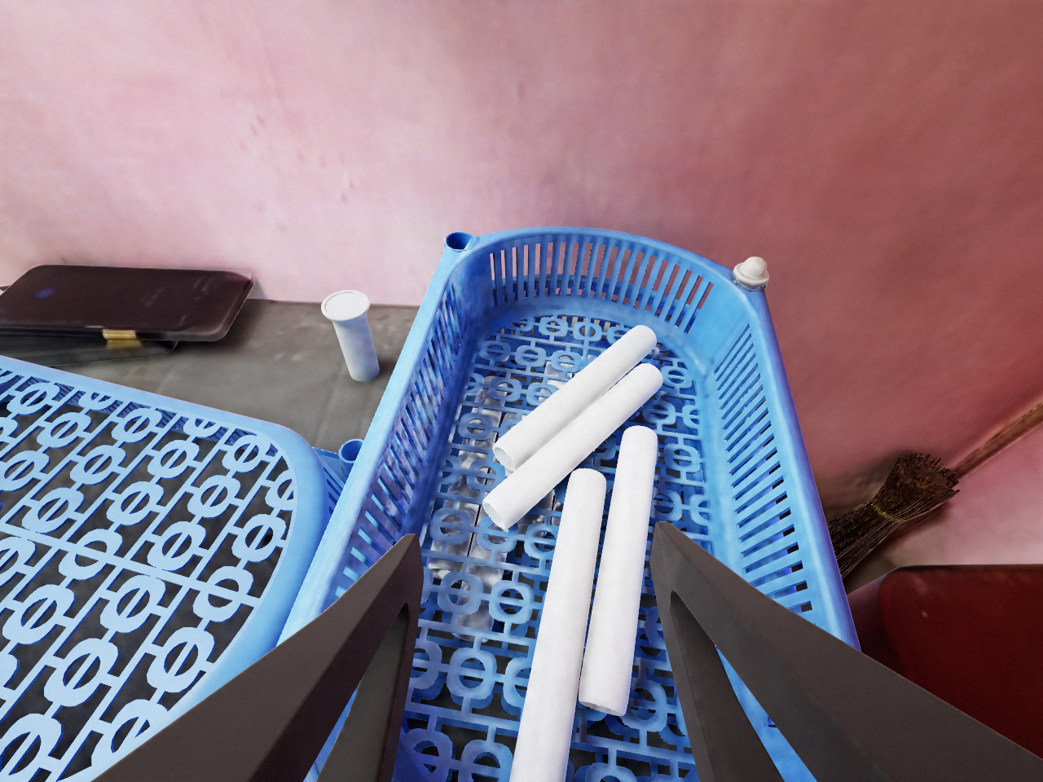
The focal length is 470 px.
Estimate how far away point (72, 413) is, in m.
0.25
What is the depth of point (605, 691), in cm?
18.7
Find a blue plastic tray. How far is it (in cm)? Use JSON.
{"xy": [323, 467], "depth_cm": 25.1}
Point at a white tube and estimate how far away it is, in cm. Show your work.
Position in the image: (638, 381)
Endpoints: (490, 518), (658, 369)
Apparent size = √((658 - 490)² + (518 - 369)²) = 225 px
Physical size ≈ 13.8 cm
Distance = focal length · physical size / apparent size = 470 · 13.8 / 225 = 28.8 cm
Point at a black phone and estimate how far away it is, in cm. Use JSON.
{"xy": [174, 301], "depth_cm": 36.4}
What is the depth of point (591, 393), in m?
0.28
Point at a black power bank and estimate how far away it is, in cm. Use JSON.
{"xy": [85, 345], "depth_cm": 34.1}
